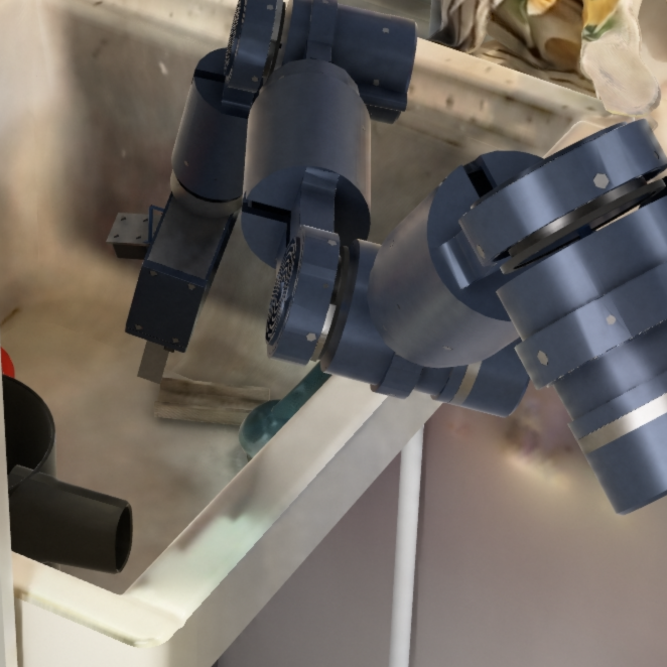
As far as I can tell, the surface at (343, 441) is 1.66 m from the camera.
From the viewpoint of this photo, the floral print cloth at (575, 3) is 1.99 m away.
The depth of the surface at (529, 5) exceeds that of the surface at (613, 430) by 0.75 m.
The surface at (589, 658) is more remote from the camera than the surface at (465, 88) by 0.39 m.
Comparing the surface at (487, 464) with the surface at (397, 422), the object at greater depth is the surface at (487, 464).
